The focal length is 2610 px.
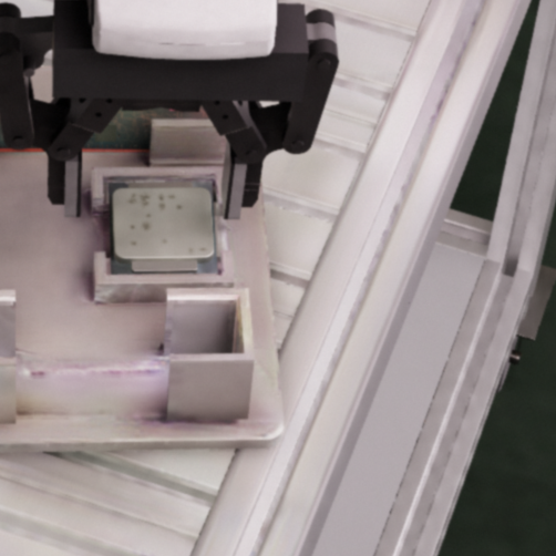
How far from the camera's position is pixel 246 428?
1.064 metres

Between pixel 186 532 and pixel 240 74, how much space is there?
0.682 feet

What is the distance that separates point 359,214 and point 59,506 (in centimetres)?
20.3

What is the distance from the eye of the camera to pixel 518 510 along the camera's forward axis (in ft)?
6.789

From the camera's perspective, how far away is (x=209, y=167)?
113.4 cm

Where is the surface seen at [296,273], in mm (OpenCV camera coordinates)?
(8, -2, 1129)

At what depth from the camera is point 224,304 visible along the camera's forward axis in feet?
3.474

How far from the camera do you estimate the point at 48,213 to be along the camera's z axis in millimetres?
1128

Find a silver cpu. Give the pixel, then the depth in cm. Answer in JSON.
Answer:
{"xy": [178, 217], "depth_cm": 111.1}

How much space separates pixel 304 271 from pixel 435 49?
0.152 meters

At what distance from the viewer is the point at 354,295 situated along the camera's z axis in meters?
1.137

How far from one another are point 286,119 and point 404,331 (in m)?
0.936

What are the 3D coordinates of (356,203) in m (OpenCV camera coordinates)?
(0.035, -0.033, 1.154)

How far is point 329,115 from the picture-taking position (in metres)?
1.187

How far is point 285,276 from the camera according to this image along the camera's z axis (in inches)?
44.83
